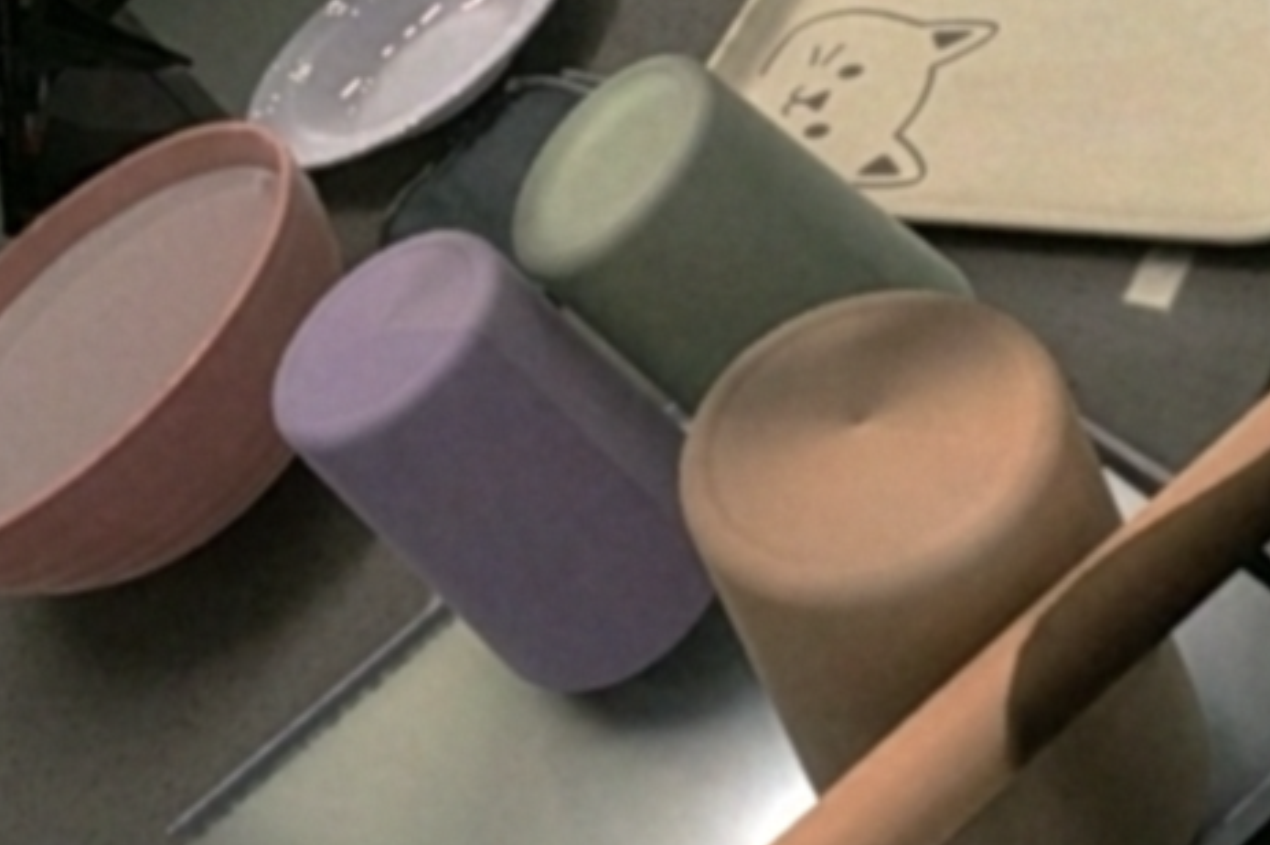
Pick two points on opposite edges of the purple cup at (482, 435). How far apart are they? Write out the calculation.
Real size ≈ 12.8 cm
Endpoints: (334, 286), (682, 635)
Size in the image = √((682 − 334)² + (635 − 286)²) = 493 px
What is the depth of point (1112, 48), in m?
0.423
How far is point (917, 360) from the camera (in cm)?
19.4
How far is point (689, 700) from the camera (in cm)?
32.0
